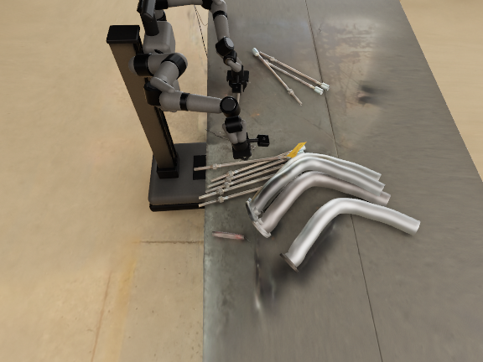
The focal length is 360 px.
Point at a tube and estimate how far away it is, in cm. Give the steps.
Position in the image: (230, 179)
Edge pixels: (208, 187), (284, 158)
Span in the image = √((284 - 208)² + (187 - 158)²) = 81 px
Real span ≈ 35.2 cm
Depth = focal length · real span / span in the image = 360 · 35.2 / 81 = 156.4 cm
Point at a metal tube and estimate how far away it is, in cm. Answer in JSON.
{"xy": [290, 157], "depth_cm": 155.1}
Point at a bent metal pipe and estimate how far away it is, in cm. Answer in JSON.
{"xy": [327, 166], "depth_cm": 144.6}
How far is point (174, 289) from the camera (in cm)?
217.2
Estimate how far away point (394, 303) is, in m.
1.271
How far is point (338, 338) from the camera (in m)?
1.201
